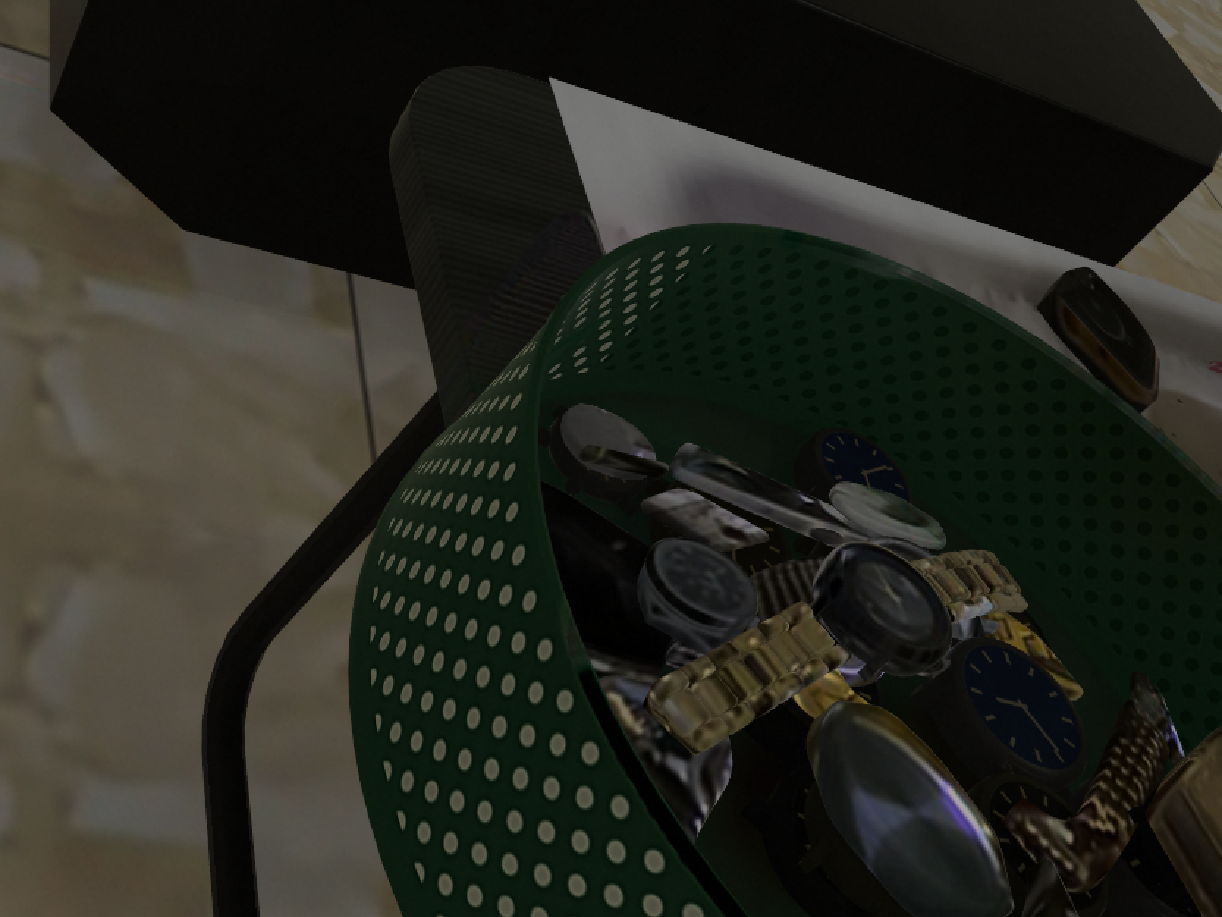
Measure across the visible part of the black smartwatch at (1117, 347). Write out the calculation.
Actual size ~ 5.0 cm
Edge pixels: (1053, 283), (1158, 388)
Size in pixels = sqrt((1158 - 1053)**2 + (388 - 283)**2) = 148 px
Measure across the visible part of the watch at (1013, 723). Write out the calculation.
Actual size ~ 3.6 cm
Edge pixels: (943, 670), (1080, 774)
Size in pixels = sqrt((1080 - 943)**2 + (774 - 670)**2) = 172 px
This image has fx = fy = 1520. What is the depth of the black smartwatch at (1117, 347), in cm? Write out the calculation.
Depth = focal length * actual size / size in pixels = 1520 * 5.0 / 148 = 51.4 cm
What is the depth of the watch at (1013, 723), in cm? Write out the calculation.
Depth = focal length * actual size / size in pixels = 1520 * 3.6 / 172 = 31.8 cm
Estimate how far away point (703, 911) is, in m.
0.219
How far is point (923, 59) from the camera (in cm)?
69.7
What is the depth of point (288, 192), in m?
0.694
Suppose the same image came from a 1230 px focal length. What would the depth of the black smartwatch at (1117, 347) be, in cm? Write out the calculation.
Depth = focal length * actual size / size in pixels = 1230 * 5.0 / 148 = 41.6 cm
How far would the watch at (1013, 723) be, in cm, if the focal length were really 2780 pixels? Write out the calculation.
Depth = focal length * actual size / size in pixels = 2780 * 3.6 / 172 = 58.2 cm
